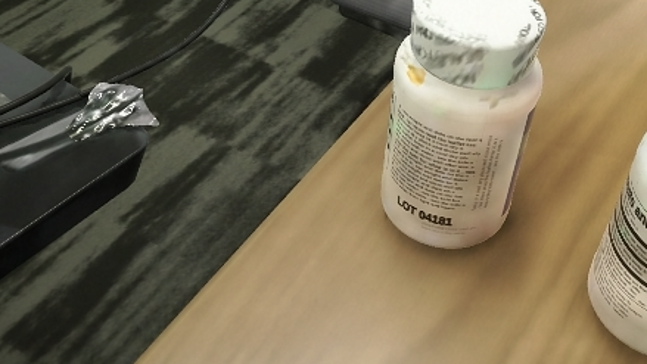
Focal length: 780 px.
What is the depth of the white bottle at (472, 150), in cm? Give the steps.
True size ≈ 4.3 cm
Edge pixels: (387, 134), (521, 159)
Size in the image = √((521 - 387)² + (159 - 134)²) = 136 px
Distance = focal length × true size / size in the image = 780 × 4.3 / 136 = 24.7 cm
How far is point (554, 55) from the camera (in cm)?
35.8
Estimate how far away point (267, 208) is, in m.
1.667
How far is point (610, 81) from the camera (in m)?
0.347
